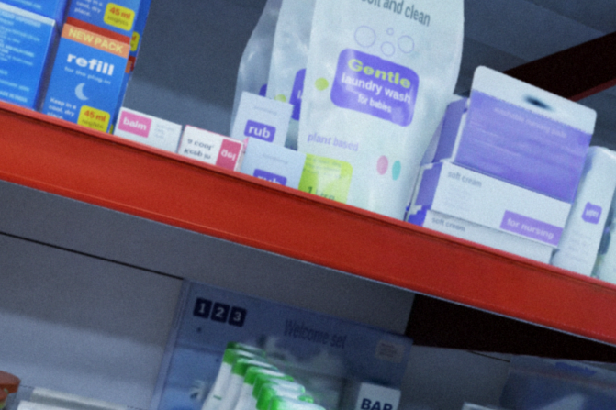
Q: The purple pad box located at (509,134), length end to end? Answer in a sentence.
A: I'd say 5.0 inches.
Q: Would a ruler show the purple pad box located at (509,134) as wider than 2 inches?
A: yep
